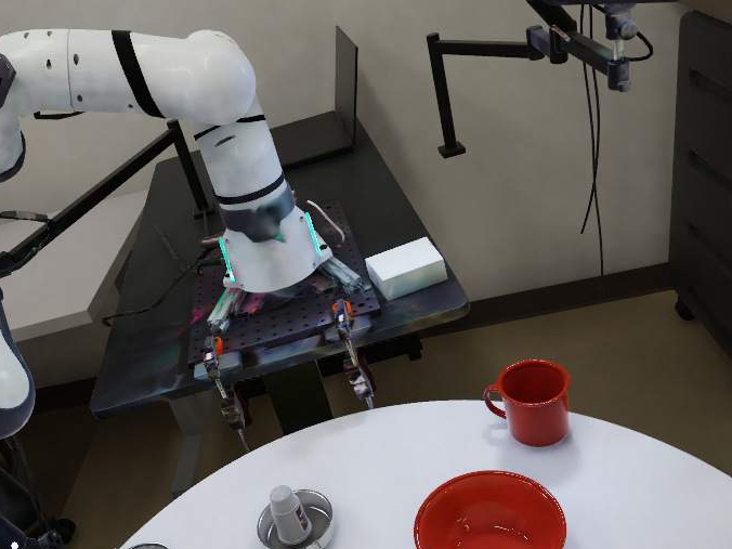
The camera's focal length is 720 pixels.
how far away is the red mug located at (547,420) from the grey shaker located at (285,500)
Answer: About 0.343 m.
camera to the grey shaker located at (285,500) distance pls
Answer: About 0.878 m.
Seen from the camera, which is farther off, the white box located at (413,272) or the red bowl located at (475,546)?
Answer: The white box.
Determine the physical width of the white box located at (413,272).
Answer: About 0.120 m.
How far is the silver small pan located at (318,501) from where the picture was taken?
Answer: About 0.939 m.
